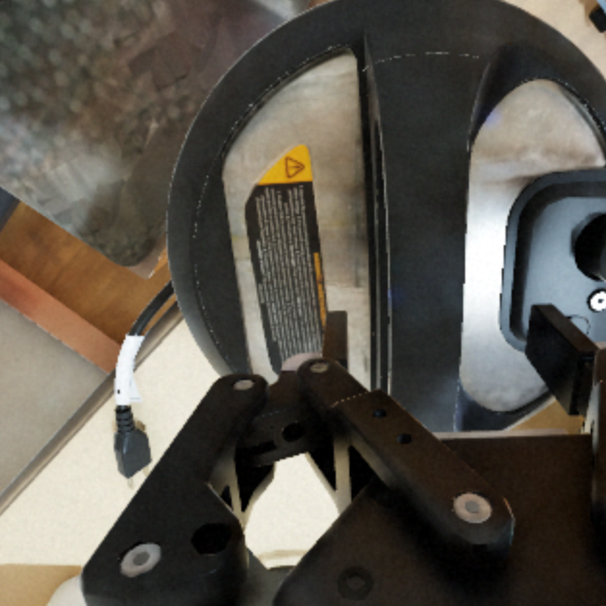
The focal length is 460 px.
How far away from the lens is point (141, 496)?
3.27 inches

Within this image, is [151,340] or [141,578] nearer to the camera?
[141,578]

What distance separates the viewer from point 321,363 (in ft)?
0.393

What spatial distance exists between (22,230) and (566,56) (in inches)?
47.31

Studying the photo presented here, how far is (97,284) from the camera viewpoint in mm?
1170

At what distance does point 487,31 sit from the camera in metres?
0.182

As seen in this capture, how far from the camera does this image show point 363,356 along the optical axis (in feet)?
0.800

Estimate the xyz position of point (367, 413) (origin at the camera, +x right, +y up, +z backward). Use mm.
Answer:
(13, -22, -91)

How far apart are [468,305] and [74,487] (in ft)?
1.058

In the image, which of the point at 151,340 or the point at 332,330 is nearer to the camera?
the point at 332,330

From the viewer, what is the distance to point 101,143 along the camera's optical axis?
1.790 feet

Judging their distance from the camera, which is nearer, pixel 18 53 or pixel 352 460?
pixel 352 460

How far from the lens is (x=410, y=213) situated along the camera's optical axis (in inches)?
6.64

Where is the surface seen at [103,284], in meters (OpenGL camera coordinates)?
(-0.467, 0.044, -1.169)

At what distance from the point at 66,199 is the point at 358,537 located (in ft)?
1.997

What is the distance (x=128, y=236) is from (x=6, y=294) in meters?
0.669

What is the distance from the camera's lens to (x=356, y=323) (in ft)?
0.774
